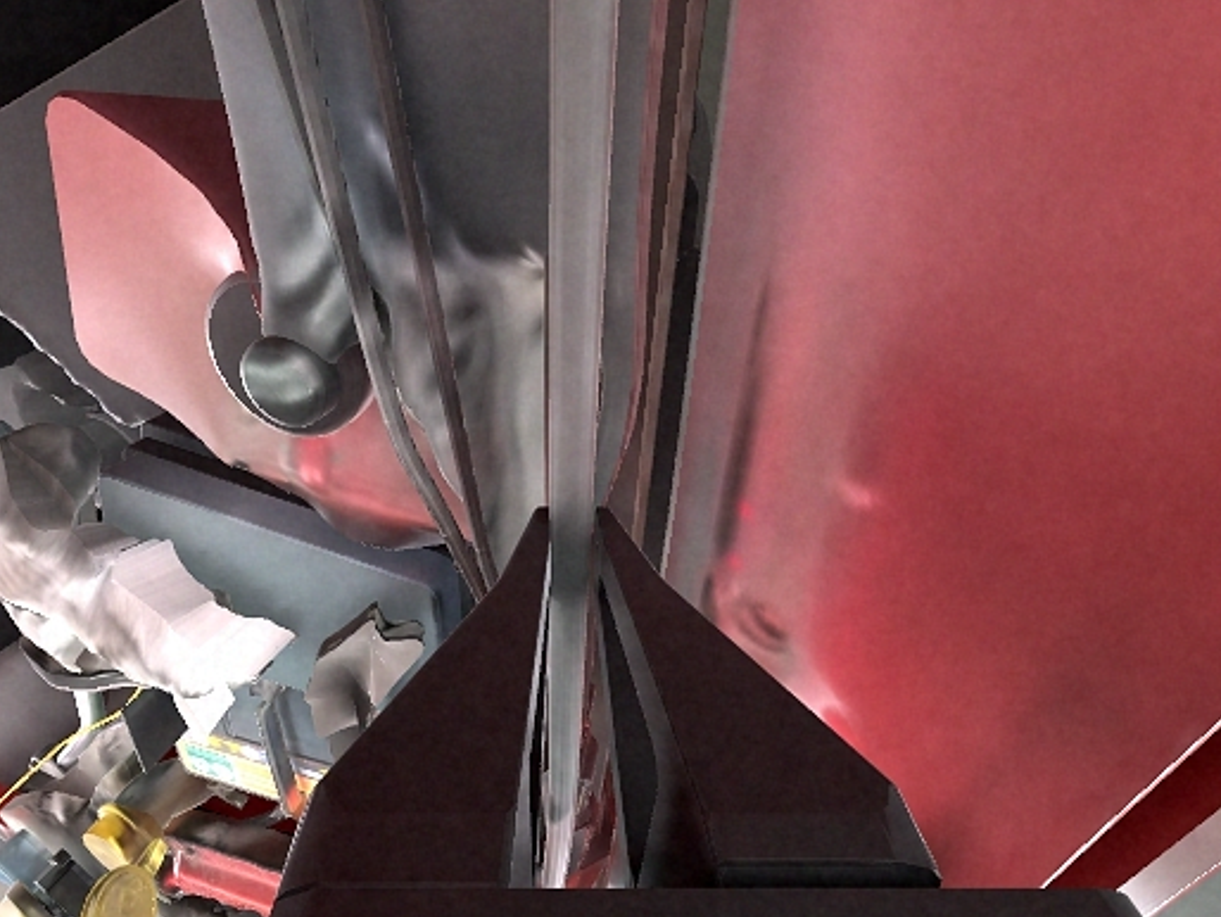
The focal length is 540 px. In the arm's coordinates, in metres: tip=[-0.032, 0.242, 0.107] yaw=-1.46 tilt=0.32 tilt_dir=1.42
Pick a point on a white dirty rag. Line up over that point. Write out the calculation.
White dirty rag: at (60, 559)
Where the gripper would land: (583, 499)
Error right in the image ≈ -0.229 m
Error up in the image ≈ -0.084 m
Image right, in the arm's axes = (cos(yaw), sin(yaw)) = (cos(-1.46), sin(-1.46)) = (0.111, -0.994)
Image up, in the arm's axes = (-sin(yaw), cos(yaw)) = (0.994, 0.111)
Move = error right × image right + error up × image up = -0.229 × (0.111, -0.994) + (-0.084) × (0.994, 0.111) = (-0.109, 0.218) m
New position = tip + move = (-0.032, 0.242) + (-0.109, 0.218) = (-0.141, 0.460) m
Length of the move = √((-0.109)² + 0.218²) = 0.244 m
Lined up before moving (within 0.02 m)? 0.244 ≥ 0.02, so no
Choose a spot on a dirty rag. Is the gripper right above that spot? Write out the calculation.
Dirty rag: at (340, 671)
Where the gripper would land: (583, 499)
Error right in the image ≈ -0.108 m
Error up in the image ≈ -0.126 m
Image right, in the arm's axes = (cos(yaw), sin(yaw)) = (cos(-1.46), sin(-1.46)) = (0.111, -0.994)
Image up, in the arm's axes = (-sin(yaw), cos(yaw)) = (0.994, 0.111)
Move = error right × image right + error up × image up = -0.108 × (0.111, -0.994) + (-0.126) × (0.994, 0.111) = (-0.137, 0.093) m
New position = tip + move = (-0.032, 0.242) + (-0.137, 0.093) = (-0.169, 0.335) m
Length of the move = √((-0.137)² + 0.093²) = 0.166 m
Lined up (within 0.02 m)? 0.166 ≥ 0.02, so no
